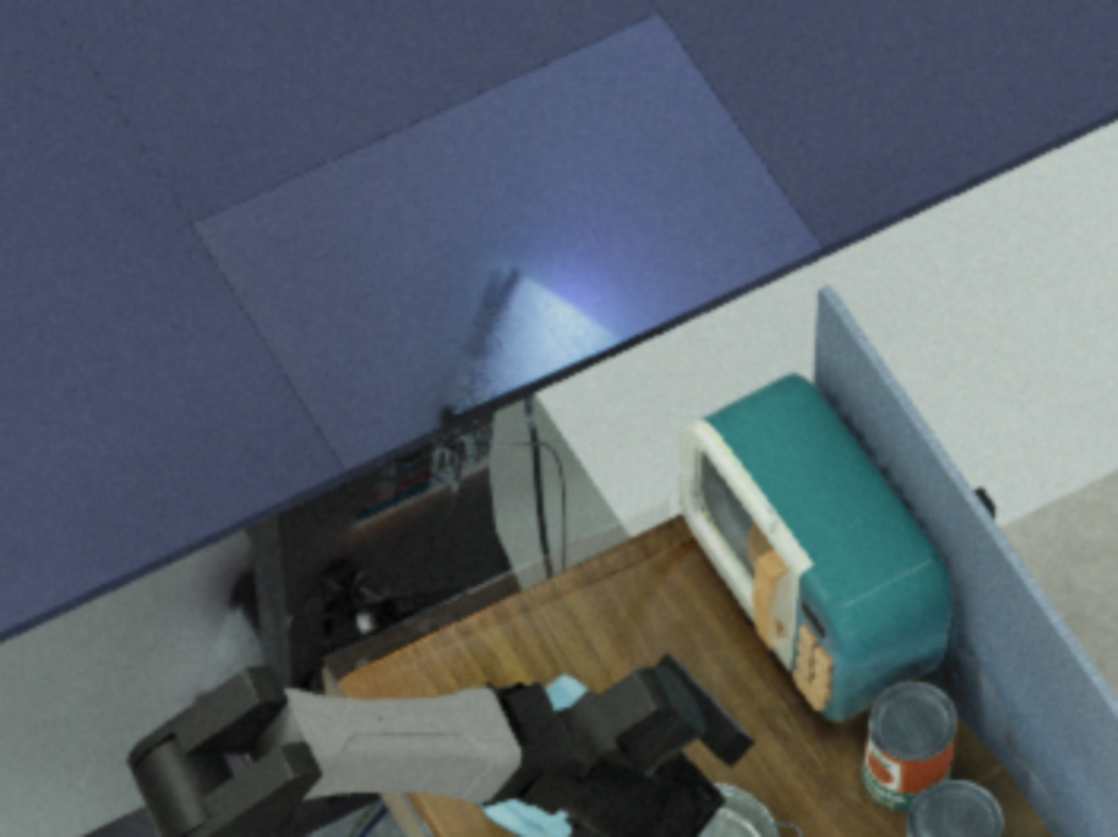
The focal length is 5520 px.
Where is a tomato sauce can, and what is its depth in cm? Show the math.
Pixel: (914, 753)
Edge pixels: (902, 811), (918, 682)
Span in the image = √((918 − 902)² + (811 − 682)²) = 130 px
Actual span ≈ 10.0 cm
Distance = focal length × actual span / span in the image = 5520 × 10.0 / 130 = 424.6 cm
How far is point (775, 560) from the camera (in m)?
4.07
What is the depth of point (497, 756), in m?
3.72
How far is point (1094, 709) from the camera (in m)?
3.90
